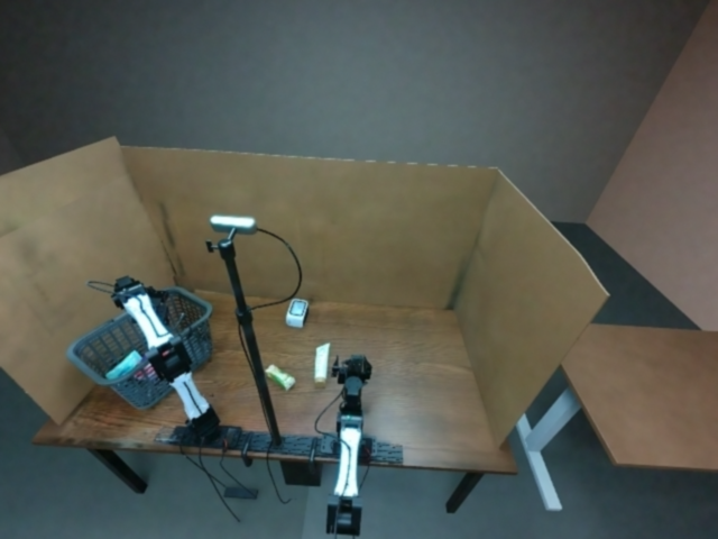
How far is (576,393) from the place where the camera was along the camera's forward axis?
1381mm

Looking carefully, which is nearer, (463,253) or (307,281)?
(463,253)

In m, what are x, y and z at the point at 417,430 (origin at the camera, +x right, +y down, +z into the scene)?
(0.229, 0.627, 1.201)

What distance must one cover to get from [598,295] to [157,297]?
133.4 cm

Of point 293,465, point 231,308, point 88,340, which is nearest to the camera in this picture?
point 88,340

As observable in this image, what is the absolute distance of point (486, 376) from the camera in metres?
1.285

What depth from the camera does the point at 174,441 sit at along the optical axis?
3.638 ft

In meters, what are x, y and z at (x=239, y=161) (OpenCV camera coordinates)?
(-0.496, -0.449, 1.281)

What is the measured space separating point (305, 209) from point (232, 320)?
0.707 m

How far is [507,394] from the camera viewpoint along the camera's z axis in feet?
3.628

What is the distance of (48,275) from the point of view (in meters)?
1.058

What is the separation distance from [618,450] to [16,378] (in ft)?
7.003

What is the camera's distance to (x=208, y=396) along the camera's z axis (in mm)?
1268

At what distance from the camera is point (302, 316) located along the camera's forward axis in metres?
1.565

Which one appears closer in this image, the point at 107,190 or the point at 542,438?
the point at 107,190

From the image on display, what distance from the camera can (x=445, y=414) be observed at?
49.48 inches

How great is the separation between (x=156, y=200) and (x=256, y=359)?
105.5 cm

